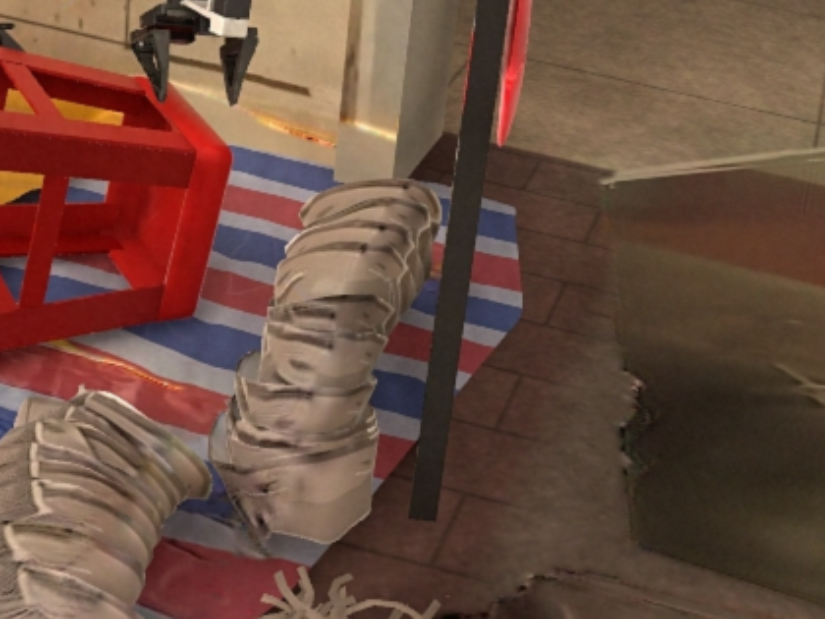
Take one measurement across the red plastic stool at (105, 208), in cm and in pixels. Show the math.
Physical span ≈ 29.3 cm
Opposite edges: (105, 71), (105, 330)
Apparent span = 330 − 71 = 259 px
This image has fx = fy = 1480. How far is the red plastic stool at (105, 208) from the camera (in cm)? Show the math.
Distance = focal length × physical span / apparent span = 1480 × 29.3 / 259 = 167.4 cm
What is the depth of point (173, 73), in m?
2.044
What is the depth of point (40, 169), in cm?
144.8
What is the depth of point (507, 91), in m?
1.169
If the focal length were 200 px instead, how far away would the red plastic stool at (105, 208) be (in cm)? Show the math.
Distance = focal length × physical span / apparent span = 200 × 29.3 / 259 = 22.6 cm
